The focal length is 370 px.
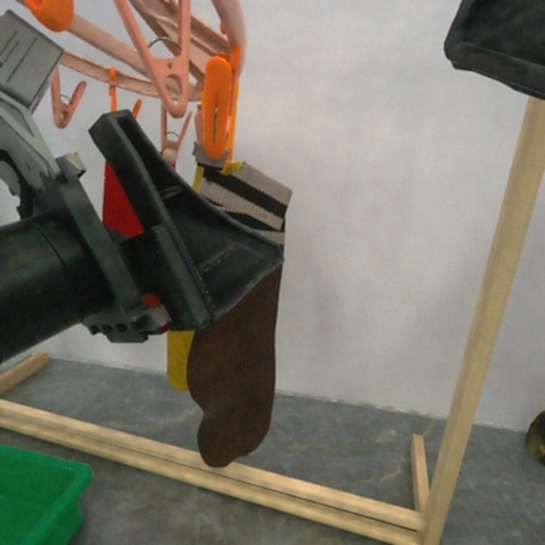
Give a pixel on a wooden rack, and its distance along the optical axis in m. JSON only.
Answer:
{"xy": [436, 506], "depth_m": 0.326}

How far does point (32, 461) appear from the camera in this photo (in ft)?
1.23

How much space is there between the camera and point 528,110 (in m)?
0.23

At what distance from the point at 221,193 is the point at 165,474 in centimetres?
33.7

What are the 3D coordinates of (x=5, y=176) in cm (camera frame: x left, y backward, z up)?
(13.5, -18.8, 4.8)

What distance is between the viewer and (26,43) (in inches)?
6.45

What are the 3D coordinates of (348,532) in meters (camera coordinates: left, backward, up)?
(-0.078, -0.380, -0.265)

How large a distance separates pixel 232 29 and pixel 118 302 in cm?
16.2

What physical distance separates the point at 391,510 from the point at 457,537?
0.293 feet

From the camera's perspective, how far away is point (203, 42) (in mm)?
249

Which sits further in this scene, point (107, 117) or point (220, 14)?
point (220, 14)

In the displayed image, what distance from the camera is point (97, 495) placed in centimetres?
40.8

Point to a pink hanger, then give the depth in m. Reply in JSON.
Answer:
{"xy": [212, 51], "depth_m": 0.247}

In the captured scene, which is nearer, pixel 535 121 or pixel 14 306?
pixel 14 306

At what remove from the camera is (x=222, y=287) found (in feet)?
0.66

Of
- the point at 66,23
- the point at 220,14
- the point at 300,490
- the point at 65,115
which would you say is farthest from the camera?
the point at 65,115

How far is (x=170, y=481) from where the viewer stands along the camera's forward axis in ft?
1.40

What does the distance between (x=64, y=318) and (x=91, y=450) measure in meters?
0.36

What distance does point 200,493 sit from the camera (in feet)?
1.36
